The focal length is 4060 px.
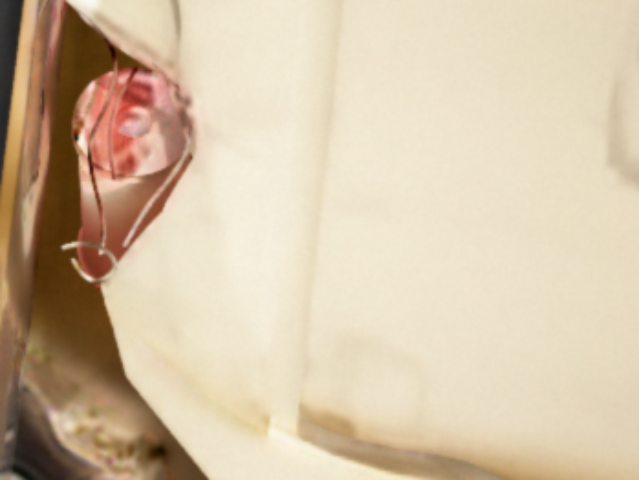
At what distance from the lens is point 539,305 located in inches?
19.82

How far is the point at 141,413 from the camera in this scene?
557mm

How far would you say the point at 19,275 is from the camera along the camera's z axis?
1.756 ft

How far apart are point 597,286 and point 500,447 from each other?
2.6 cm

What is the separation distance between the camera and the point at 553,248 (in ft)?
1.664

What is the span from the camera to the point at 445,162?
513mm

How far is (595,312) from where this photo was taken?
19.81 inches

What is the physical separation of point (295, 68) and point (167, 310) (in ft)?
0.127

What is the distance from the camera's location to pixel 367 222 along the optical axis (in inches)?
20.03

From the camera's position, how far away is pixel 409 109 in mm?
516

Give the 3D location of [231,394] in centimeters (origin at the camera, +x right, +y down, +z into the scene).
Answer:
(-1.1, 1.9, 50.1)

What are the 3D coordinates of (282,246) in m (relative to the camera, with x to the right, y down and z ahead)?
(-0.005, 0.001, 0.511)

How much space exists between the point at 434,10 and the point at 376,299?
43 millimetres

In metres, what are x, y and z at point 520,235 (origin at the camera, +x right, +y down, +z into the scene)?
(0.025, -0.001, 0.508)

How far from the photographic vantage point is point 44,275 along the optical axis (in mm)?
565

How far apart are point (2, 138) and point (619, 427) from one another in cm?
12.2

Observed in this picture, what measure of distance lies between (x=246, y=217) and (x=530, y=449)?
49 millimetres
